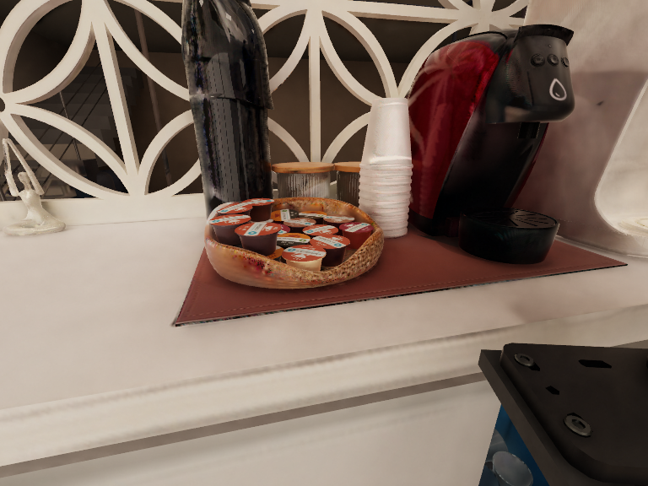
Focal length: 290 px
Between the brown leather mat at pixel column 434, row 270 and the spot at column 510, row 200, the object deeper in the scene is the spot at column 510, row 200.
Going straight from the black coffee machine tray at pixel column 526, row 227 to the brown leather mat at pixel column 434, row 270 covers 11.2 cm.
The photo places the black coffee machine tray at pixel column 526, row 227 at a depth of 32.3 cm.
